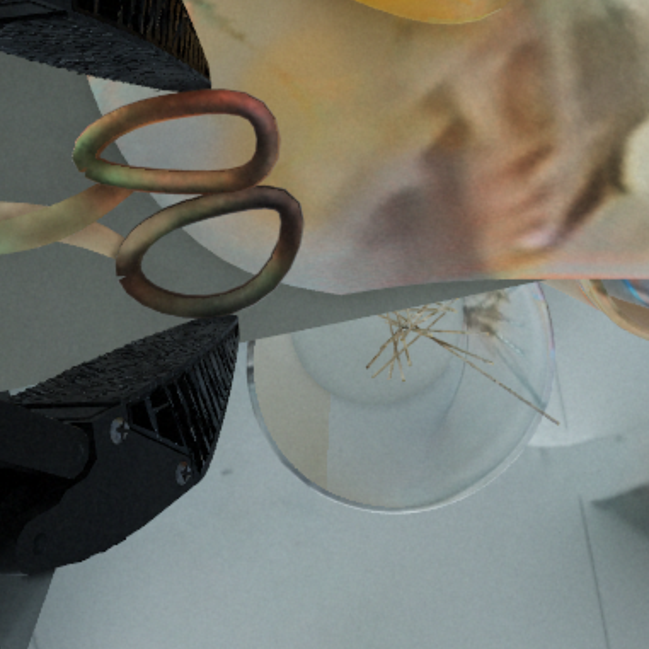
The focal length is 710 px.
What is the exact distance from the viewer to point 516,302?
2.591ft

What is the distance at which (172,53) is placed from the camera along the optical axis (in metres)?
0.160

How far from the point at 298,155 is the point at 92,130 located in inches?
3.59

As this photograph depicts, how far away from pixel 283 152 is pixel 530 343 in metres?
0.572

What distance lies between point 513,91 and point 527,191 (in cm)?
3.9

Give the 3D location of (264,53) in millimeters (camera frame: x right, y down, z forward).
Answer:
(-21, -99, 260)

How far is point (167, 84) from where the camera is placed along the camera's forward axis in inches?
7.26

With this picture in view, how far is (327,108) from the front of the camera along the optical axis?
26.4cm

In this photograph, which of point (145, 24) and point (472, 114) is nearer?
point (145, 24)

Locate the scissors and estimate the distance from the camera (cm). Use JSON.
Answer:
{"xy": [36, 229], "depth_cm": 19.7}

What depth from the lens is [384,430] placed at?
95.1 cm

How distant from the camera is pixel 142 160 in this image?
26.6cm

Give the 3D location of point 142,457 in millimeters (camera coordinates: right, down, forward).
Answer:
(-33, 25, 143)

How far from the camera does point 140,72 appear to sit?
6.67 inches

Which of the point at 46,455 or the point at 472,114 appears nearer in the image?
the point at 46,455

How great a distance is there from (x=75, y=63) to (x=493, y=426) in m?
0.721

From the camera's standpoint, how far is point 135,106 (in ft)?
0.623
